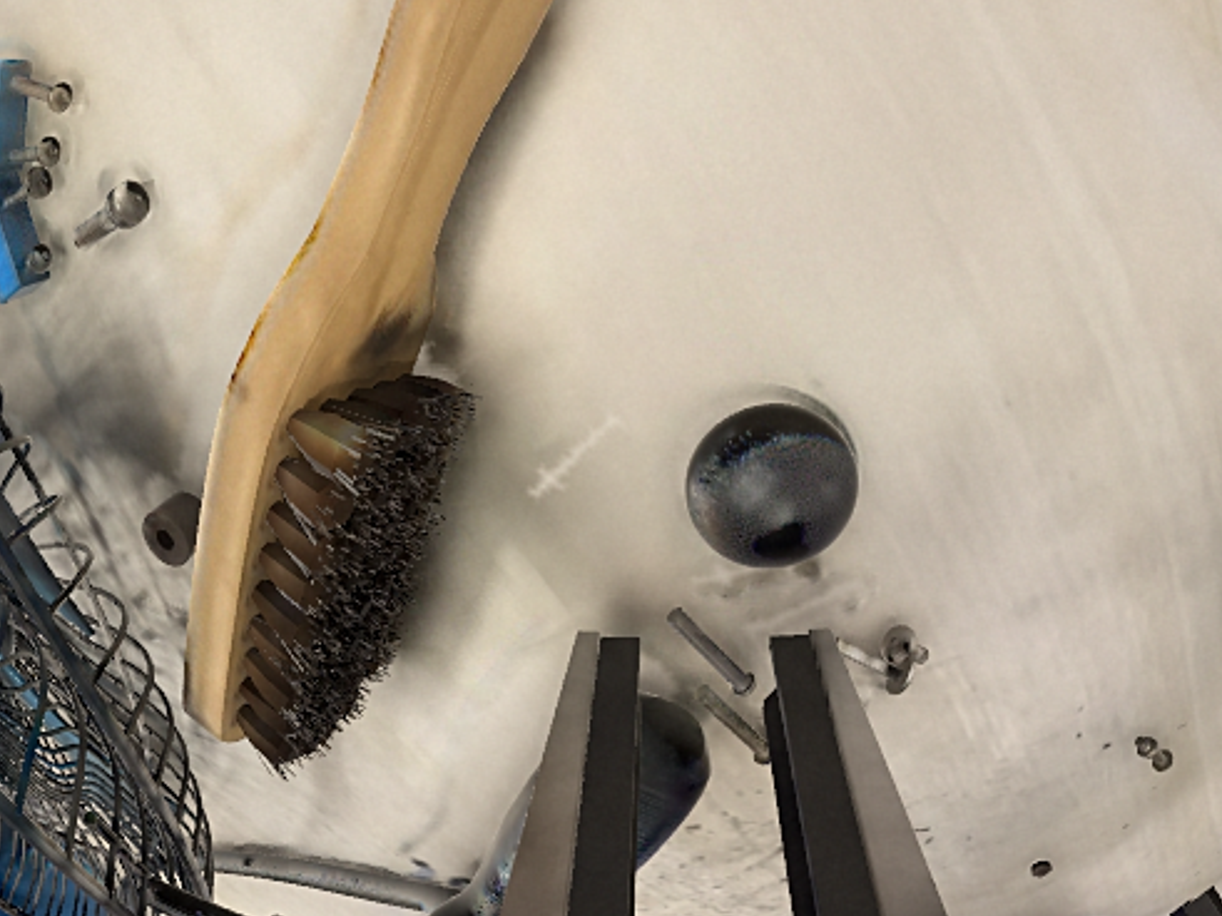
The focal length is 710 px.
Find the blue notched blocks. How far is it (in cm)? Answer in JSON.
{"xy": [6, 78], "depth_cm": 9.3}
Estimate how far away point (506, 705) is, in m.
0.157
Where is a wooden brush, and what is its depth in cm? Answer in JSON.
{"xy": [307, 449], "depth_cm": 9.0}
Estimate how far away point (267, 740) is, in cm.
10.9
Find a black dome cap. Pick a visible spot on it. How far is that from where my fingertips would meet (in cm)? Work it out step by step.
Where the fingertips would meet: pixel (704, 678), depth ≈ 13.2 cm
Black dome cap: pixel (790, 499), depth ≈ 12.2 cm
Ahead = object depth - fingertip depth = 12.2 - 13.2 = -1.0 cm
Right of the fingertips ≈ 1.4 cm
Down from the fingertips ≈ -3.7 cm
Straight-line distance = sqrt(ahead^2 + right^2 + down^2) = sqrt((-1.0)^2 + 1.4^2 + (-3.7)^2) = 4.1 cm
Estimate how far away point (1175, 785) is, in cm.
18.0
